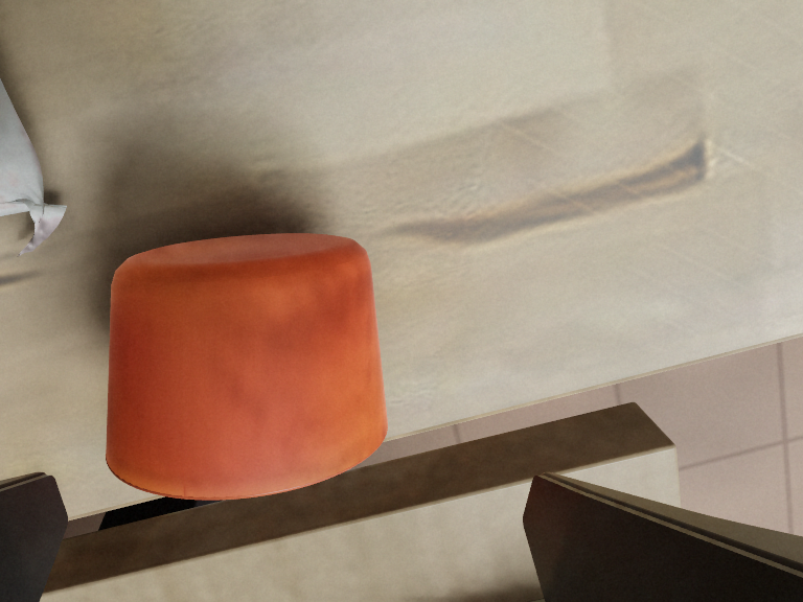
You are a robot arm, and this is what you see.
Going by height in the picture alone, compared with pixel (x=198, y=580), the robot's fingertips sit higher.
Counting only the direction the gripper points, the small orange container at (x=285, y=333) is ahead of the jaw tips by 4.2 cm.
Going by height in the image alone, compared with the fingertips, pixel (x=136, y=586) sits lower.
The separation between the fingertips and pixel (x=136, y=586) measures 23.9 cm.
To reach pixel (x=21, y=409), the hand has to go left.
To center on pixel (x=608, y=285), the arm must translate right.
